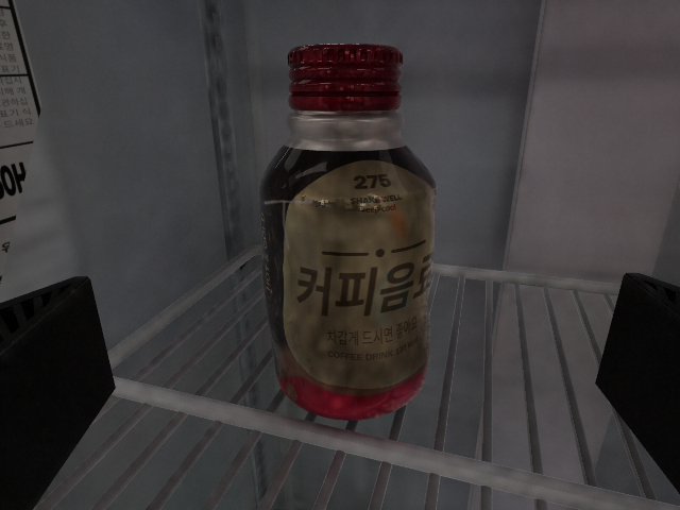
- point (326, 199) depth value: 0.133 meters.
- foreground pick, point (631, 282) vs point (359, 392): Point (631, 282).
- lens-to-point (397, 358) distance: 0.155 meters.
- point (265, 203) observed depth: 0.148 meters.
